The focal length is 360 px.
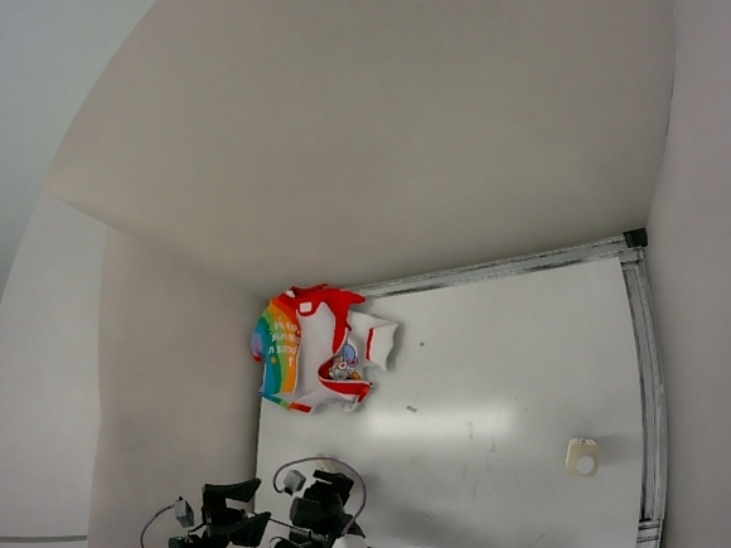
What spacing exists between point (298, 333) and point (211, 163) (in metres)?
0.652

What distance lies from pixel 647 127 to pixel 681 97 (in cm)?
10.8

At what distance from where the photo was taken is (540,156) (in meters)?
0.552

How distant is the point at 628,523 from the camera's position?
477 millimetres

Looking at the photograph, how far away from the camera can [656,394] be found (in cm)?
56.9

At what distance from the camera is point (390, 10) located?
0.340 metres

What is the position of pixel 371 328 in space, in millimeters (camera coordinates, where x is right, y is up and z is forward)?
(15, -146, 959)

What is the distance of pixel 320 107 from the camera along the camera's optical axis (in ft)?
1.608

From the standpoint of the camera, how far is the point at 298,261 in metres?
0.991

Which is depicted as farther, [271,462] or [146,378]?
[271,462]

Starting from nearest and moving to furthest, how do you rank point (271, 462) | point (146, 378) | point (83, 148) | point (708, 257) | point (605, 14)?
point (605, 14)
point (708, 257)
point (83, 148)
point (146, 378)
point (271, 462)

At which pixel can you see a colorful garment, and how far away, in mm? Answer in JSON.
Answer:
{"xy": [300, 350], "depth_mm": 1090}

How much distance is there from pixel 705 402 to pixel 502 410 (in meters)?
0.455

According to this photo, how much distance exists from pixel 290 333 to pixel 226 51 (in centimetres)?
87.5

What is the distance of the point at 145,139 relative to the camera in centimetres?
52.8

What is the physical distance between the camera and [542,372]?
0.721 metres

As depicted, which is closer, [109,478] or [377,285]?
[109,478]

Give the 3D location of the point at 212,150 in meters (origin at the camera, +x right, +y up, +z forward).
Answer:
(-0.271, 0.221, 0.571)
